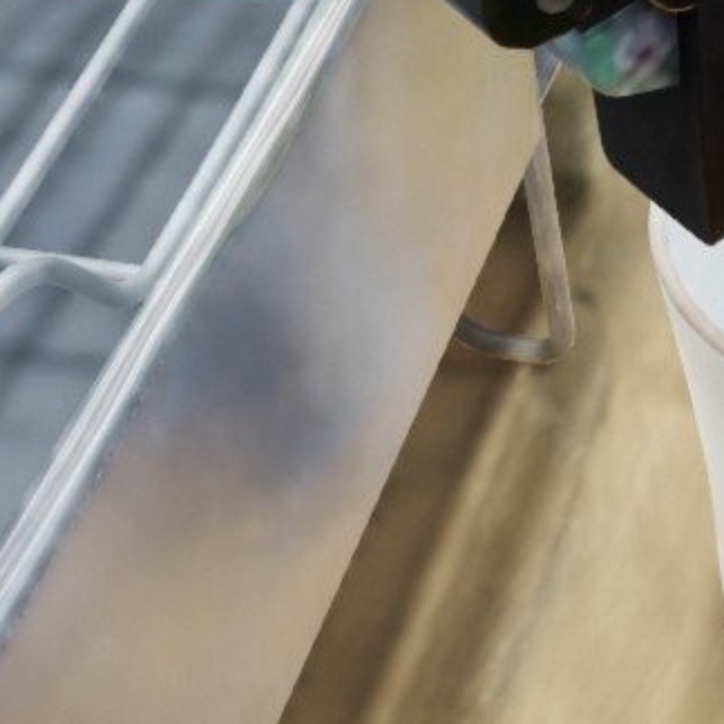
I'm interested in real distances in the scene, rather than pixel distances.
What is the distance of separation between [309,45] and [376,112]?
0.018m

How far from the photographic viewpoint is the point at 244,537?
279mm

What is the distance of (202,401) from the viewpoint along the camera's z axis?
0.870 feet

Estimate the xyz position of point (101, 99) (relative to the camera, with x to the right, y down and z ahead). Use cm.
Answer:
(-4.9, -4.9, 44.4)

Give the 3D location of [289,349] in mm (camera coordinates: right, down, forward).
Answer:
(-9, -1, 285)

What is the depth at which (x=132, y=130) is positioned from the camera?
0.436m

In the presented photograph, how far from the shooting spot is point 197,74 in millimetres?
445

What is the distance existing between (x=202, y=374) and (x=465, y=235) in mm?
84

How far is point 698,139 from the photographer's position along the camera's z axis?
0.839 ft

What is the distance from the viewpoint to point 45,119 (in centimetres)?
44.2

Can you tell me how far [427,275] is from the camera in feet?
1.069

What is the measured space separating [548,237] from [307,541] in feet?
0.341

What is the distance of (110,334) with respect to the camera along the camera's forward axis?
39.6 cm

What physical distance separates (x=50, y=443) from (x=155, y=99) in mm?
88

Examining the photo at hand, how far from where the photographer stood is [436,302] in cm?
33.1

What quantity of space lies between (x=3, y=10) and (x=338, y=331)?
19.8 centimetres

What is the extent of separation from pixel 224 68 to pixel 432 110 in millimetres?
134

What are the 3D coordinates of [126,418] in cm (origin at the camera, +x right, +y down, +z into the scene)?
(-2.5, 0.6, 25.1)
